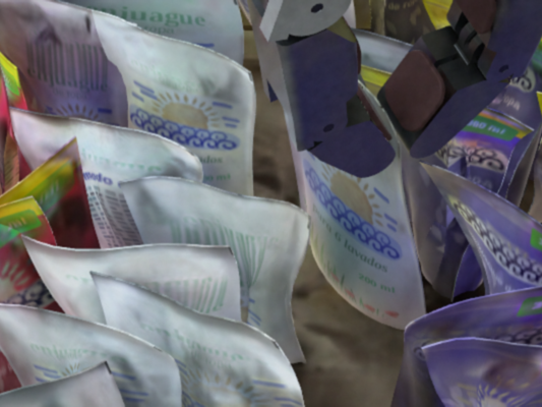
Need depth of the point at (x=352, y=287) from the camera.
A. 1055 mm B. 746 mm
B

Which is further into the scene, the point at (x=289, y=180) or the point at (x=68, y=133)?
A. the point at (x=289, y=180) B. the point at (x=68, y=133)
A

Tell me how far into the scene the point at (x=247, y=199) sits, measured from the camera.
A. 1429 mm B. 6487 mm C. 3045 mm D. 671 mm
D

What is the distance between the point at (x=289, y=180) and the point at (x=273, y=389), measured point to point?
A. 848 mm B. 1589 mm C. 241 mm D. 452 mm
C

how about the point at (x=463, y=330), is it farther than 900 mm from the camera
A. No B. Yes
A

